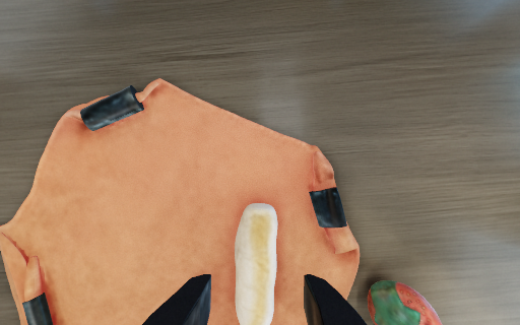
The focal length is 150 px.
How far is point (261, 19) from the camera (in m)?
0.150
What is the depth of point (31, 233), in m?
0.137
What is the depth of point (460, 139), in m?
0.142
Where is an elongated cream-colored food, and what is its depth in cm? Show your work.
Pixel: (256, 282)
Edges: (235, 264), (275, 264)
Span in the image = 275 - 235 = 40 px
Real span ≈ 3.1 cm
Depth = focal length · real span / span in the image = 150 · 3.1 / 40 = 11.6 cm
